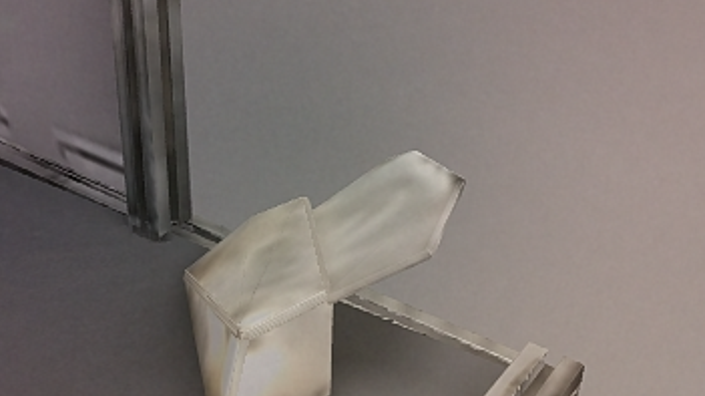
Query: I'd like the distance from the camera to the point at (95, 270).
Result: 52.0 cm
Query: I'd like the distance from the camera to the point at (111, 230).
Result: 56.2 cm
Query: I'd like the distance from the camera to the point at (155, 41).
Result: 48.8 cm
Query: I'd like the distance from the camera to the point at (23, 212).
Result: 57.9 cm
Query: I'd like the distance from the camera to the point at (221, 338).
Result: 41.0 cm
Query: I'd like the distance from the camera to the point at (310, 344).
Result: 40.4 cm
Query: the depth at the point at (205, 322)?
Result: 44.5 cm
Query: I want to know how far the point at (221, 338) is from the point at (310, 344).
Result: 4.3 cm
